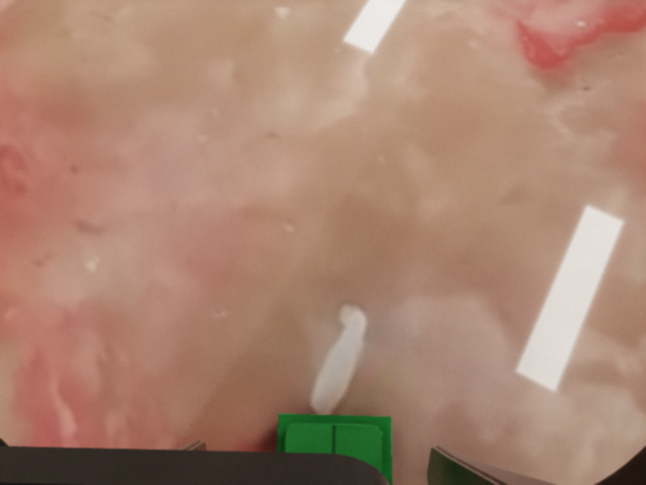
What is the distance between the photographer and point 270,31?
234mm

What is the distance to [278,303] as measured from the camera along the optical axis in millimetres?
194

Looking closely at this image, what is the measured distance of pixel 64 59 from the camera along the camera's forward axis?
9.14 inches

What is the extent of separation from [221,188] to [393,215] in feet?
0.205

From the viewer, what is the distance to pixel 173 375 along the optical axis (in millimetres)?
187

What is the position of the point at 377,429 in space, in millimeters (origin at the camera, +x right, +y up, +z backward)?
(15, -50, -156)

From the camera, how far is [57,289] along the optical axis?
0.650ft

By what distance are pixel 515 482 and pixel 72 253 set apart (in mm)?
162

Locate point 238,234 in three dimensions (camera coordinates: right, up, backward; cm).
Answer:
(-3.0, 0.3, -20.3)

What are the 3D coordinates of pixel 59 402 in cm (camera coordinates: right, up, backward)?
(-8.4, -5.1, -18.5)

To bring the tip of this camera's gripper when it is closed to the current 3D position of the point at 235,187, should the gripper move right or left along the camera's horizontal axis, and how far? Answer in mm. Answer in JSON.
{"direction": "left", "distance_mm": 31}

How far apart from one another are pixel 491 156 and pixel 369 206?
49mm

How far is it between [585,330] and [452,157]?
0.075 meters

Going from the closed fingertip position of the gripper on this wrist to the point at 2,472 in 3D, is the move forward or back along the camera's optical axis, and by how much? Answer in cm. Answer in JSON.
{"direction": "back", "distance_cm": 11.8}

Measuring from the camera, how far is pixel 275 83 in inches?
8.86

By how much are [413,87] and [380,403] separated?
0.118 metres

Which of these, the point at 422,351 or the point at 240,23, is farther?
the point at 240,23

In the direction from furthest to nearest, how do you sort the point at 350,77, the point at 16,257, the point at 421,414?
the point at 350,77
the point at 16,257
the point at 421,414

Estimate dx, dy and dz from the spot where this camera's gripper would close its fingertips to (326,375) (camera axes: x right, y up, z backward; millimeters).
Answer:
(3, 16, -29)

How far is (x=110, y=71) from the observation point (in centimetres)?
22.9

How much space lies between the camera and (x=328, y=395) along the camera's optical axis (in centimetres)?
18.3

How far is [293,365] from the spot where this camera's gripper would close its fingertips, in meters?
0.036

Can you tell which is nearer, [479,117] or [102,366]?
[102,366]

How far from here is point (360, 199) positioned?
20.7 cm

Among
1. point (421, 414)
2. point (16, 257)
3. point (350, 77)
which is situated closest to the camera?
point (421, 414)
